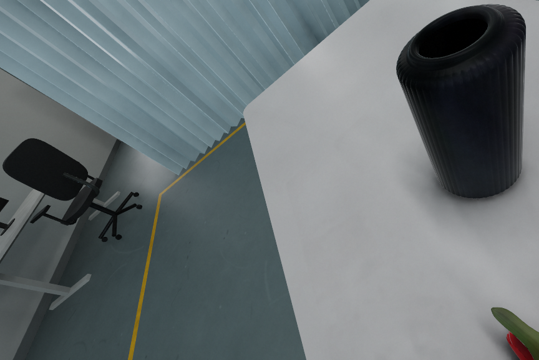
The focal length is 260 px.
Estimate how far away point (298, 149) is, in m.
0.576
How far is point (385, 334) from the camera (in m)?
0.298
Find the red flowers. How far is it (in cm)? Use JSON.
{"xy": [535, 348], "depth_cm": 19.1}
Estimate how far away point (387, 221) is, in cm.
36.9
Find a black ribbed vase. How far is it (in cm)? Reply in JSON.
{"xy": [481, 44], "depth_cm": 18.5}
